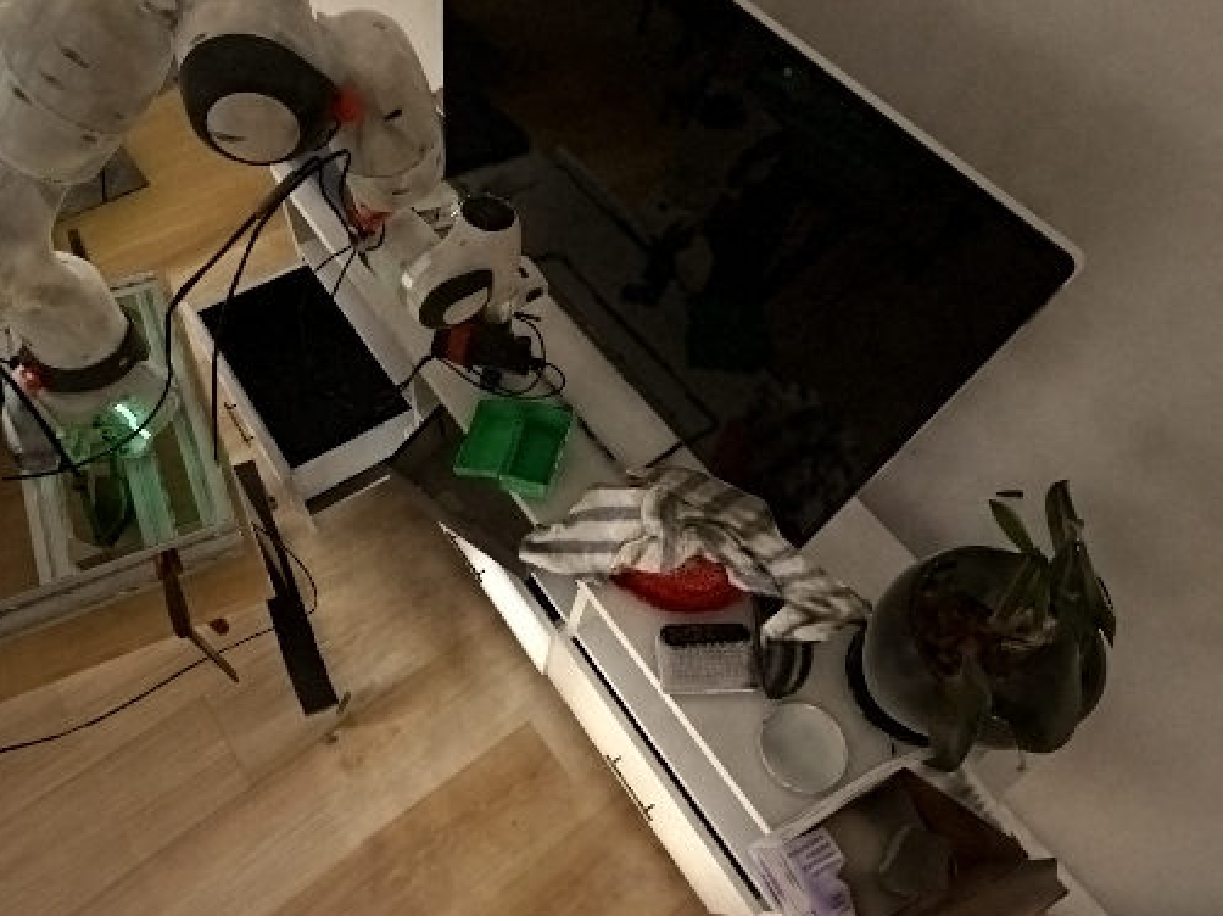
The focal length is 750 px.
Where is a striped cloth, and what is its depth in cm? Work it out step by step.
Position in the image: (817, 607)
Edges: (574, 506), (854, 593)
Apparent span = √((854 - 574)² + (593 - 506)²) = 293 px
Actual span ≈ 40.3 cm
Depth = focal length × actual span / apparent span = 750 × 40.3 / 293 = 103.2 cm
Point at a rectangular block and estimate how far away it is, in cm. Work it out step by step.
Position in the image: (680, 668)
Edges: (657, 659), (754, 656)
Apparent span = √((754 - 657)² + (659 - 656)²) = 97 px
Actual span ≈ 13.5 cm
Depth = focal length × actual span / apparent span = 750 × 13.5 / 97 = 104.4 cm
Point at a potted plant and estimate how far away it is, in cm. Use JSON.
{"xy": [1017, 678], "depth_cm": 68.4}
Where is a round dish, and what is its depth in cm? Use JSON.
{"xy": [807, 763], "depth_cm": 99.4}
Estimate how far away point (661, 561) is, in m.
1.020
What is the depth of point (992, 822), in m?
0.836
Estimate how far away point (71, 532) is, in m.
0.982
